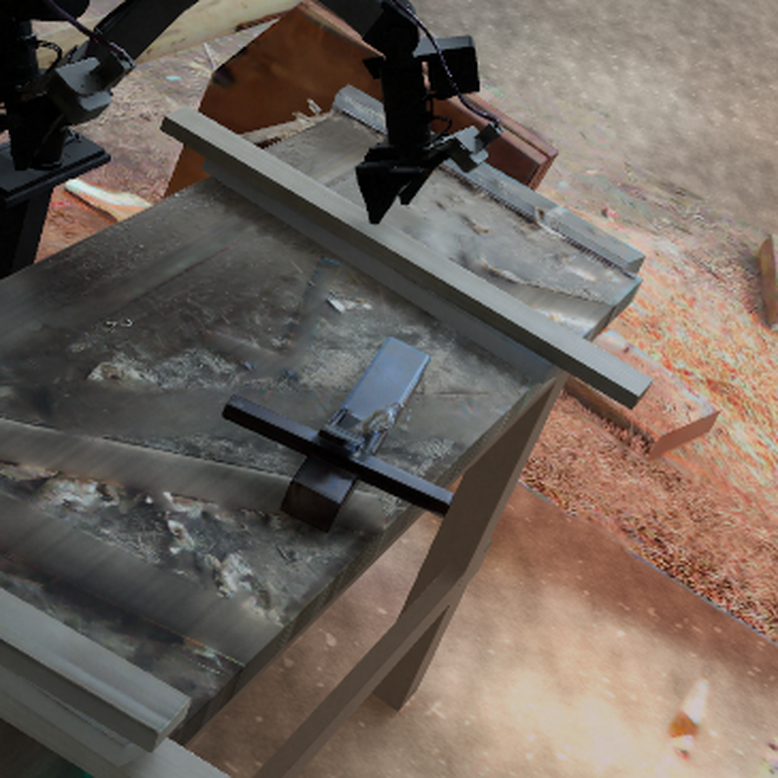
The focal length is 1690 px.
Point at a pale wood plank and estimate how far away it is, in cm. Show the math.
Location: (634, 384)
Endpoints: (168, 113), (643, 395)
Span in the image = sqrt((643 - 168)^2 + (395 - 113)^2) = 552 px
Physical span: about 76.3 cm
Distance = focal length * physical span / span in the image = 1690 * 76.3 / 552 = 233.6 cm
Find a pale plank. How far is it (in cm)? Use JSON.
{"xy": [11, 646], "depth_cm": 142.4}
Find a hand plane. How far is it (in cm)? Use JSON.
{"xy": [357, 416], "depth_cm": 193.5}
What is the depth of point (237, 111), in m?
3.550
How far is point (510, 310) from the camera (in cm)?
223.8
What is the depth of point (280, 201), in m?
2.310
